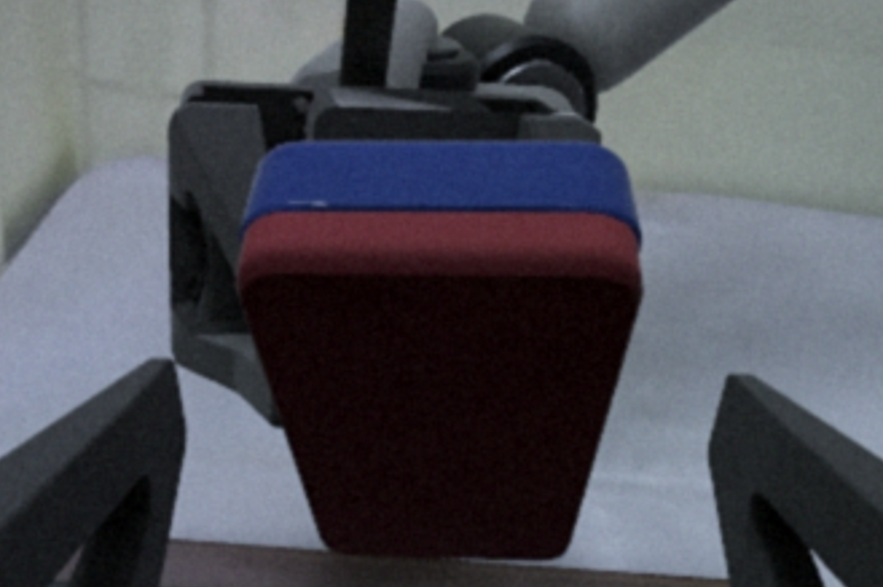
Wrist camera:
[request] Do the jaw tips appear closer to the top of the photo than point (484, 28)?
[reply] no
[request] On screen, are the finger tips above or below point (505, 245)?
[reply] below
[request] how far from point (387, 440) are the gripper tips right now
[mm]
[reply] 34 millimetres
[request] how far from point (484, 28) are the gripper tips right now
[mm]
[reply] 284 millimetres
